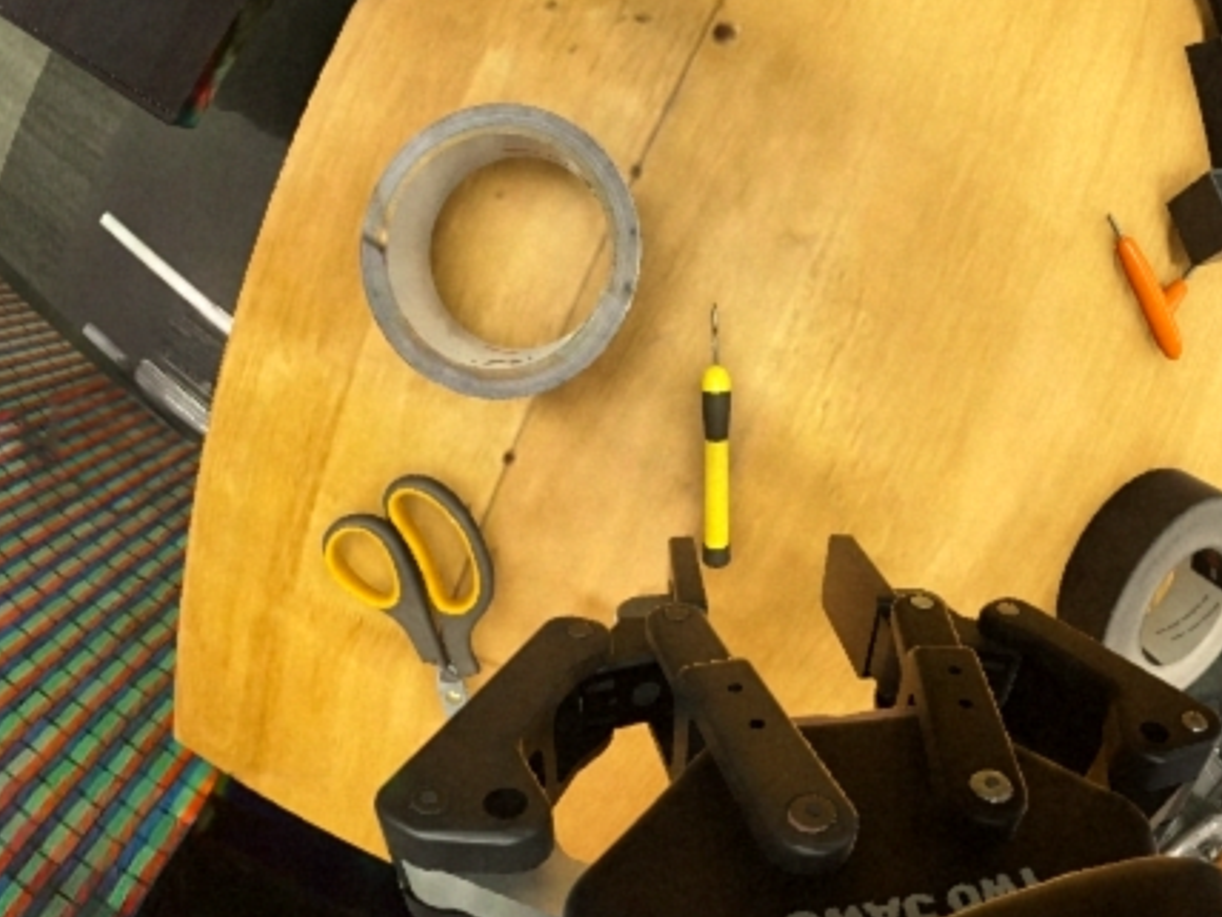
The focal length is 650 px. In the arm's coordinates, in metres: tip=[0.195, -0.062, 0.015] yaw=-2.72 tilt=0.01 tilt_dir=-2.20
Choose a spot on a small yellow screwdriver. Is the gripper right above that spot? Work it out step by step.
Small yellow screwdriver: at (720, 381)
Spot straight below the gripper: (712, 462)
Gap right in the picture: about 0.002 m
Gap up in the picture: about 0.033 m
Picture right, in the arm's axes = (cos(yaw), sin(yaw)) = (cos(-2.72), sin(-2.72)) = (-0.912, -0.409)
Picture up, in the arm's axes = (-sin(yaw), cos(yaw)) = (0.409, -0.912)
Move = gap right * picture right + gap up * picture up = 0.002 * (-0.912, -0.409) + 0.033 * (0.409, -0.912) = (0.012, -0.031) m
Goal = tip + move = (0.195, -0.062) + (0.012, -0.031) = (0.207, -0.093) m
Length of the move = sqrt(0.012^2 + (-0.031)^2) = 0.033 m
Lined up (within 0.02 m)? 0.033 >= 0.02, so no
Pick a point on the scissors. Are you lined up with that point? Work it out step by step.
Scissors: at (412, 604)
Spot straight below the gripper: (712, 462)
Gap right in the picture: about -0.131 m
Gap up in the picture: about -0.067 m
Picture right, in the arm's axes = (cos(yaw), sin(yaw)) = (cos(-2.72), sin(-2.72)) = (-0.912, -0.409)
Picture up, in the arm's axes = (-sin(yaw), cos(yaw)) = (0.409, -0.912)
Move = gap right * picture right + gap up * picture up = -0.131 * (-0.912, -0.409) + (-0.067) * (0.409, -0.912) = (0.092, 0.115) m
Goal = tip + move = (0.195, -0.062) + (0.092, 0.115) = (0.287, 0.053) m
Length of the move = sqrt(0.092^2 + 0.115^2) = 0.147 m
Lined up (within 0.02 m)? 0.147 >= 0.02, so no
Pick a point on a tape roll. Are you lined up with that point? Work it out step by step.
Tape roll: at (384, 227)
Spot straight below the gripper: (712, 462)
Gap right in the picture: about -0.115 m
Gap up in the picture: about 0.093 m
Picture right, in the arm's axes = (cos(yaw), sin(yaw)) = (cos(-2.72), sin(-2.72)) = (-0.912, -0.409)
Picture up, in the arm's axes = (-sin(yaw), cos(yaw)) = (0.409, -0.912)
Move = gap right * picture right + gap up * picture up = -0.115 * (-0.912, -0.409) + 0.093 * (0.409, -0.912) = (0.143, -0.038) m
Goal = tip + move = (0.195, -0.062) + (0.143, -0.038) = (0.338, -0.100) m
Length of the move = sqrt(0.143^2 + (-0.038)^2) = 0.148 m
Lined up (within 0.02 m)? 0.148 >= 0.02, so no
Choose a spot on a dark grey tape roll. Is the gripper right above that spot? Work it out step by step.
Dark grey tape roll: at (1217, 592)
Spot straight below the gripper: (712, 462)
Gap right in the picture: about 0.291 m
Gap up in the picture: about -0.069 m
Picture right, in the arm's axes = (cos(yaw), sin(yaw)) = (cos(-2.72), sin(-2.72)) = (-0.912, -0.409)
Picture up, in the arm's axes = (-sin(yaw), cos(yaw)) = (0.409, -0.912)
Move = gap right * picture right + gap up * picture up = 0.291 * (-0.912, -0.409) + (-0.069) * (0.409, -0.912) = (-0.294, -0.056) m
Goal = tip + move = (0.195, -0.062) + (-0.294, -0.056) = (-0.099, -0.118) m
Length of the move = sqrt((-0.294)^2 + (-0.056)^2) = 0.299 m
Lined up (within 0.02 m)? 0.299 >= 0.02, so no
